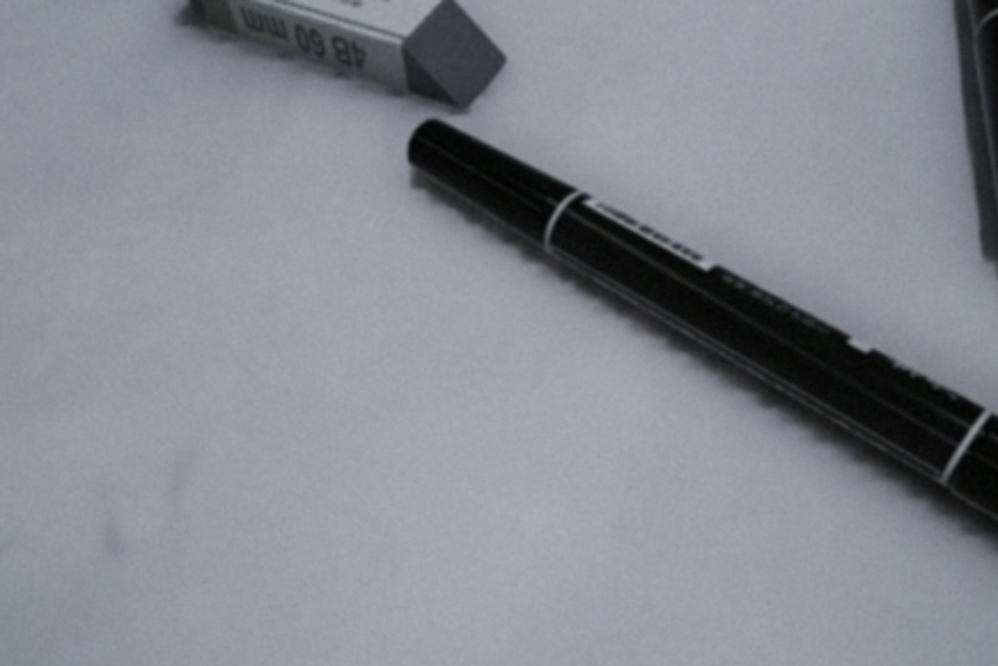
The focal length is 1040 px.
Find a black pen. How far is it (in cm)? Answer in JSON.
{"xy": [815, 368], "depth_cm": 12.9}
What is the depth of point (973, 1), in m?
0.174
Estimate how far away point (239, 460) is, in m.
0.139
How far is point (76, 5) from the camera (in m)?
0.206
